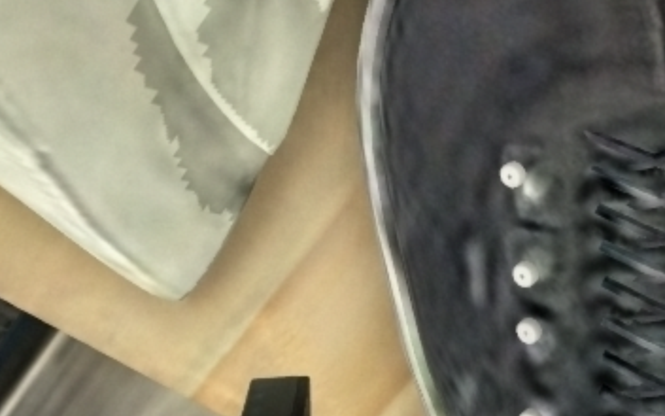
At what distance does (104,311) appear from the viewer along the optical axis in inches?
12.33

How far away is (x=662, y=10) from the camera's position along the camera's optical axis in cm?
23.4

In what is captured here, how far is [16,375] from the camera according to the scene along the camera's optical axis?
4.367 ft

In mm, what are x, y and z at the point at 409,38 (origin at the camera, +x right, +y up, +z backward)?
(15, 33, -256)

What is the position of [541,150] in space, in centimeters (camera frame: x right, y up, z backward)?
(3.9, 1.1, -24.5)

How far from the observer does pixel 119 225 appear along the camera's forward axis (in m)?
0.278

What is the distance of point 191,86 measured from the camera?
256mm

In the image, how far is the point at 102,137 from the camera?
25.3 cm

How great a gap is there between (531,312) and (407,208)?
0.123ft

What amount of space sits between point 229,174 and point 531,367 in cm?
7.6

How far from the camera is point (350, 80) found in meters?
0.289

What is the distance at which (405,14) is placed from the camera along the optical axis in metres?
0.256

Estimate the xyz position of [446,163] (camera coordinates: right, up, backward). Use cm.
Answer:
(2.2, 0.9, -25.6)

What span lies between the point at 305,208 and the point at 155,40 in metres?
0.072

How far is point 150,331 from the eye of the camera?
31.6 centimetres

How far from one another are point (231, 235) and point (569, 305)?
92 millimetres
